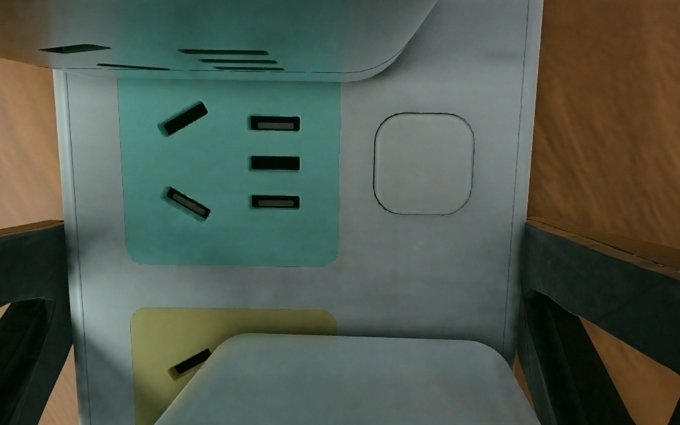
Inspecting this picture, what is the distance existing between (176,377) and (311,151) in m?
0.046

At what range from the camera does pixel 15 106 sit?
0.403 ft

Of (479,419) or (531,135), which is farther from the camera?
(531,135)

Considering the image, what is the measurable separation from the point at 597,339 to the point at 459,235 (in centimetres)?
7.3

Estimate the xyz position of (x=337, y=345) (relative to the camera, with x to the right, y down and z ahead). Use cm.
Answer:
(0.0, 2.1, 7.7)

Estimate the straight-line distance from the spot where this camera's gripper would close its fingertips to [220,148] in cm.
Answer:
2.5

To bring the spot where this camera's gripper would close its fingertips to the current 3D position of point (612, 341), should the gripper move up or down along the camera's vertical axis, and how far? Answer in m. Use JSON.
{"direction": "down", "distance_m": 0.026}

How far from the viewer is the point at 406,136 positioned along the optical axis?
0.256ft

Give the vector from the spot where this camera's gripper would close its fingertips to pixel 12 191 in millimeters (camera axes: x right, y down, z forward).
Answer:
(-77, -13, 35)

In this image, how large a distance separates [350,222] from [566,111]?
0.070 m

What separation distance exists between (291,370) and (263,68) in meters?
0.041

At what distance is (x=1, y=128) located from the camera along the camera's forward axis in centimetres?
12.4

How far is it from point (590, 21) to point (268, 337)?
102mm

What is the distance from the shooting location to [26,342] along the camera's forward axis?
79 mm

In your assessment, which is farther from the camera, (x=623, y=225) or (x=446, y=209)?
(x=623, y=225)

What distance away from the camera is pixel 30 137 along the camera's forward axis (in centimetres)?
12.4

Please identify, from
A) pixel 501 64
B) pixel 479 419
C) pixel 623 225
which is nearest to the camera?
pixel 479 419

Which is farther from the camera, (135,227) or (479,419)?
(135,227)

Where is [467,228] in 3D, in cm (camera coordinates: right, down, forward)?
(2.1, 0.3, 8.1)

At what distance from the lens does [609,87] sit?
0.385 ft

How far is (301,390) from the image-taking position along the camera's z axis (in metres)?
0.064

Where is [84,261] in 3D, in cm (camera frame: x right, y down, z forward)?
(-4.2, 0.8, 8.1)

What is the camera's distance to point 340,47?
0.145 ft

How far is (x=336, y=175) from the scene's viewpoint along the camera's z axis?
8.0cm

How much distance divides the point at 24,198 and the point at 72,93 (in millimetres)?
65

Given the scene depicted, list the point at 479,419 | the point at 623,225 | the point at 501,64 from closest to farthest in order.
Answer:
the point at 479,419, the point at 501,64, the point at 623,225

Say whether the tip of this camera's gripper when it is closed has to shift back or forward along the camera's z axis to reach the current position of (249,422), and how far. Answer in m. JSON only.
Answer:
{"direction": "back", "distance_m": 0.035}
